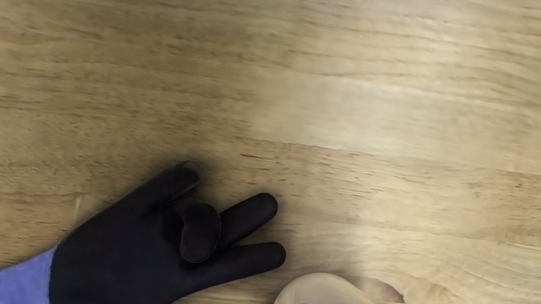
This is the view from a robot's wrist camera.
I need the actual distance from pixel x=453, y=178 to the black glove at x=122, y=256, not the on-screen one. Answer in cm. ~23.1 centimeters
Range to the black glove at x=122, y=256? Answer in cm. ~22.1 centimeters
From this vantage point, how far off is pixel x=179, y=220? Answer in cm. ~22.9 centimeters
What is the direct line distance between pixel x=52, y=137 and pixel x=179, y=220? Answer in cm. ~10.3 centimeters
